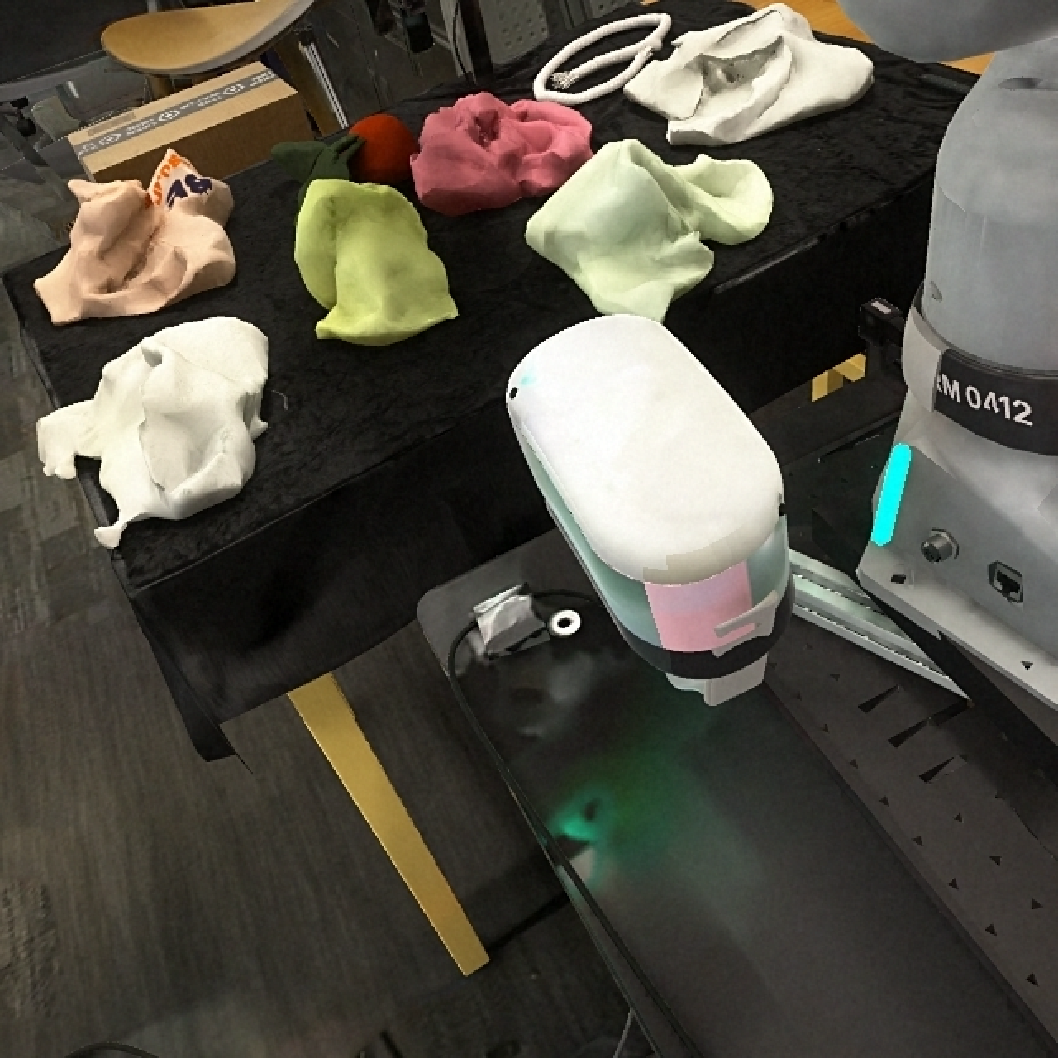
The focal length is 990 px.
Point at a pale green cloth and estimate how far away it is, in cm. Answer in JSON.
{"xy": [627, 255], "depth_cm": 81.2}
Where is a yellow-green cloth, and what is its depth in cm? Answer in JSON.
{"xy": [366, 253], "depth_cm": 82.3}
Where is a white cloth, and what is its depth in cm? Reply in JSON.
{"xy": [764, 66], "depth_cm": 97.9}
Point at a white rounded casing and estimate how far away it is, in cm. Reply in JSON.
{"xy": [640, 445], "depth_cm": 41.4}
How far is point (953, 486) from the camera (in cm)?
47.4
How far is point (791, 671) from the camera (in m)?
0.57
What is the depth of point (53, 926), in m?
1.51
